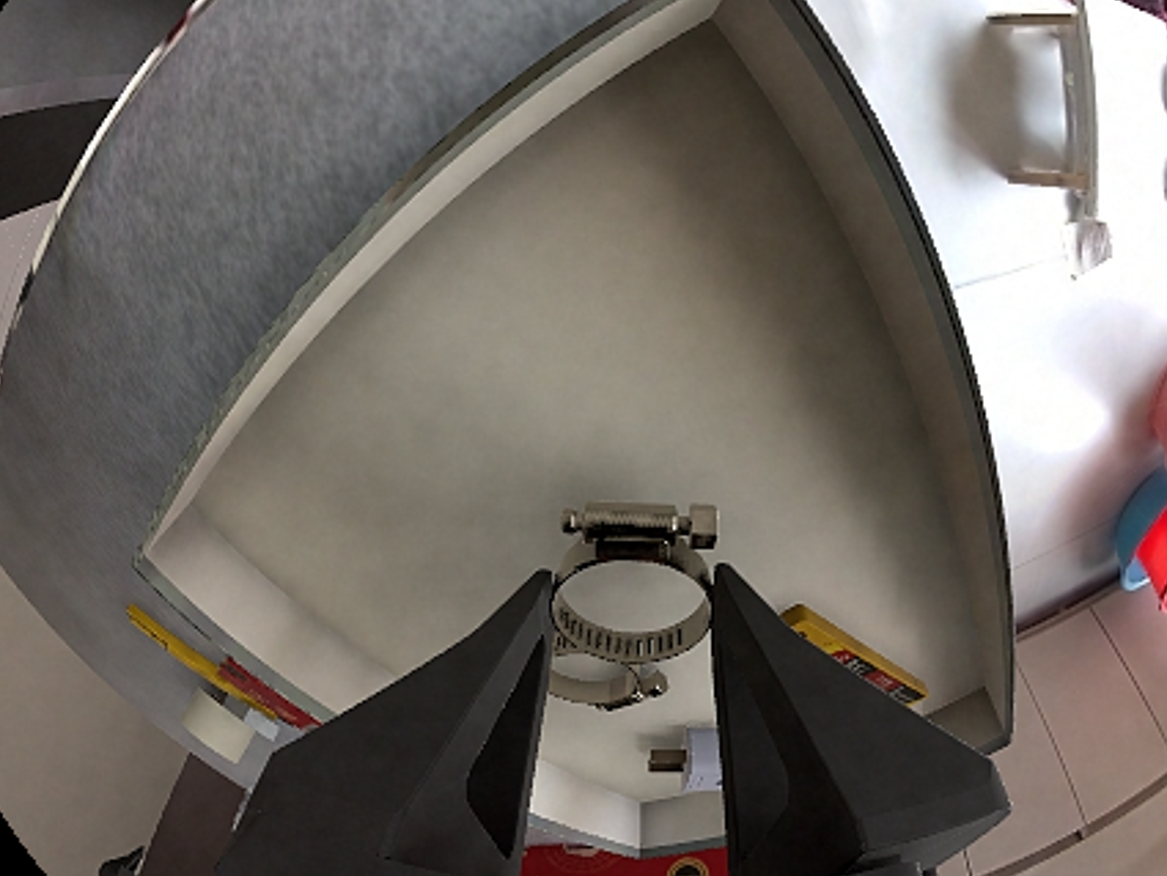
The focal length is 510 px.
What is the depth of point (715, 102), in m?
0.079
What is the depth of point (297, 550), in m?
0.141
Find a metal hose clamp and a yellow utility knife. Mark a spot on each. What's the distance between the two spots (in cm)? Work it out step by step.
Metal hose clamp: pixel (613, 520), depth ≈ 9.3 cm
Yellow utility knife: pixel (182, 652), depth ≈ 19.4 cm
Offset across the image ≈ 28.0 cm
Depth offset = 19.4 − 9.3 = 10.1 cm
Straight-line distance = √(offset across the image² + depth offset²) = √(28.0² + 10.1²) = 29.8 cm
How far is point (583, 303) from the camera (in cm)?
9.9
